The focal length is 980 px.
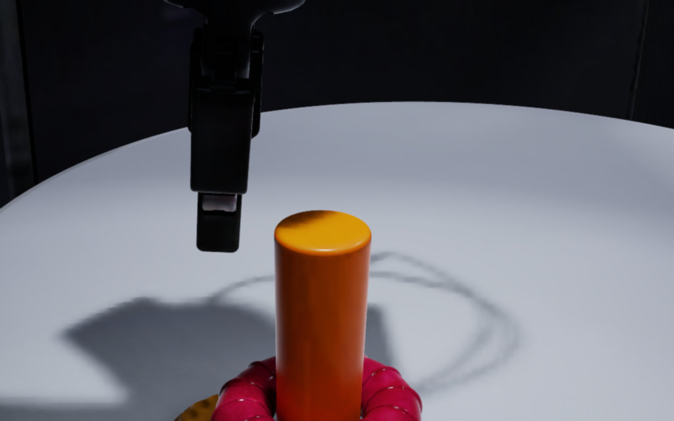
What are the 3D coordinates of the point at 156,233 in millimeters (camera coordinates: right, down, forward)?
(-154, 20, 833)

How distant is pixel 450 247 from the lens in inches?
32.69

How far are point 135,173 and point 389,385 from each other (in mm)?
569

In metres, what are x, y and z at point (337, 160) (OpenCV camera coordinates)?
(0.001, -0.052, 1.005)

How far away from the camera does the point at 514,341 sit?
695 millimetres

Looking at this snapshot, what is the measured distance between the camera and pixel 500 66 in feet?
6.725

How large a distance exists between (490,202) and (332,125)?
0.825ft

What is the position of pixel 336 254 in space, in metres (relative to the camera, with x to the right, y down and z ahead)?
(0.000, 0.018, 0.389)

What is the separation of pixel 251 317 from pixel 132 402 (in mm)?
126

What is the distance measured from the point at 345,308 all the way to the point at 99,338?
329mm

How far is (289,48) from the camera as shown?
1.689m

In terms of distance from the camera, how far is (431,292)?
0.757 metres

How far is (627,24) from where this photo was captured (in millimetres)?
2282

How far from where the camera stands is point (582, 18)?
2167mm

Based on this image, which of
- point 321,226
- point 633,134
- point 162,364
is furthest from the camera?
point 633,134

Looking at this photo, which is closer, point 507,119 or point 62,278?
point 62,278

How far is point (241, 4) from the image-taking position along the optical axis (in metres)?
0.441

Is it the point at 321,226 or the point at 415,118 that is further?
the point at 415,118

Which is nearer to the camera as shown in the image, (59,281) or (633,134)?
(59,281)

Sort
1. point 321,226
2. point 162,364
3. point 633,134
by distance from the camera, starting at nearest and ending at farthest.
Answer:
point 321,226 → point 162,364 → point 633,134

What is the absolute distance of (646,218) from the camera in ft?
2.947

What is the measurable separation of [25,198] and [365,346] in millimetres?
382

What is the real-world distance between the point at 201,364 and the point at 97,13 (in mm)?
920
